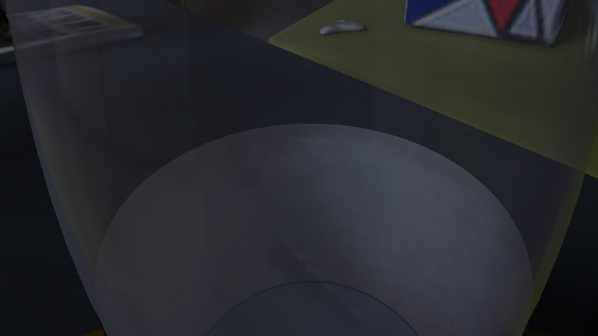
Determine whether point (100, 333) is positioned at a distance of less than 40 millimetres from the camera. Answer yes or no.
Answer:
no
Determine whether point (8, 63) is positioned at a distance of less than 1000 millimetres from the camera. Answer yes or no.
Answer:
yes
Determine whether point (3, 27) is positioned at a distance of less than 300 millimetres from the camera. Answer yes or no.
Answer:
no
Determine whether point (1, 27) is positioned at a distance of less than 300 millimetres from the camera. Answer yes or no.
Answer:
no
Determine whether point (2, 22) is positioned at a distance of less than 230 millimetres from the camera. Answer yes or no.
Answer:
no
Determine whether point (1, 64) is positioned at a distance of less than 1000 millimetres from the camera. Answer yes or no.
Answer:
yes
